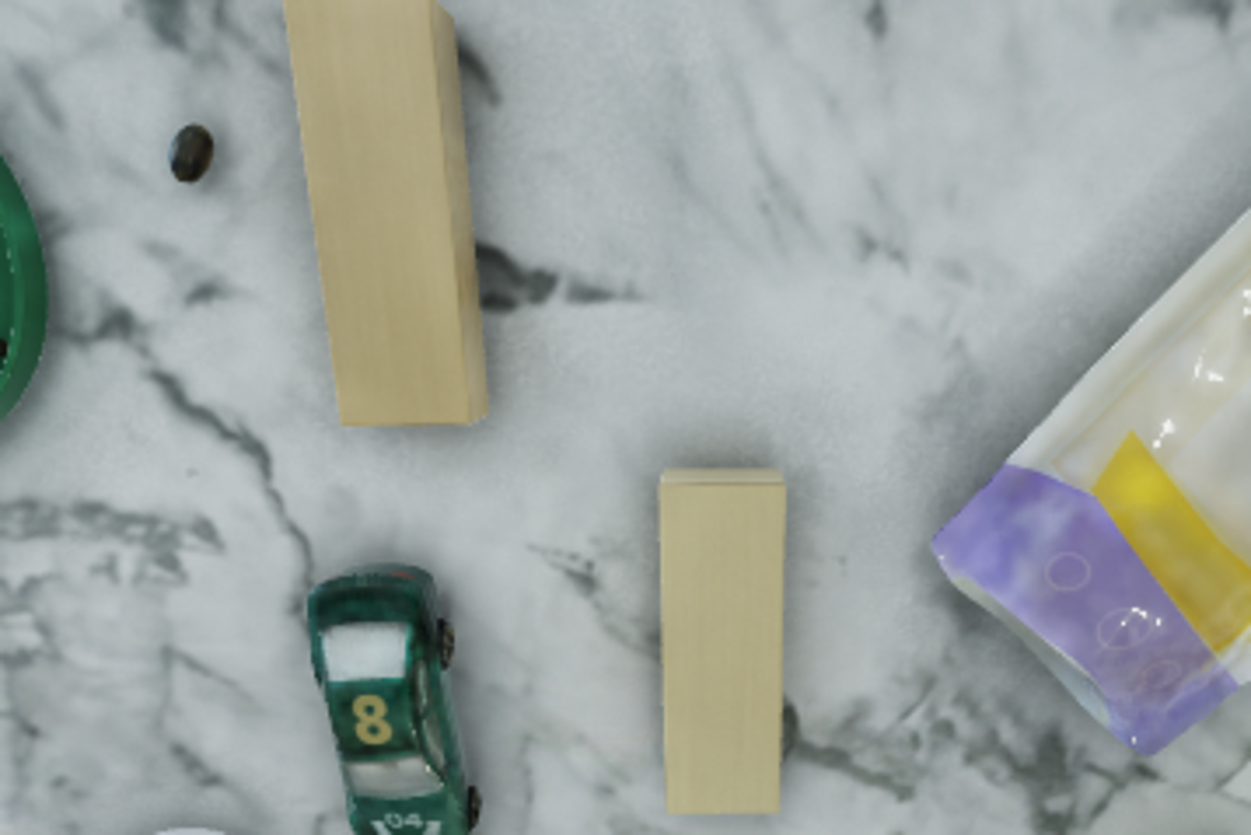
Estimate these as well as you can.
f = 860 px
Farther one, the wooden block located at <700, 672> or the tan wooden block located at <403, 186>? The wooden block, it's more distant.
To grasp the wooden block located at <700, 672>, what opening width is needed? That'd be about 2.5 cm.
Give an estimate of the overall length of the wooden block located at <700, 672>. I'd say 7.6 cm.
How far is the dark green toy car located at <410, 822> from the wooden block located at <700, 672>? It comes to 7.5 cm.
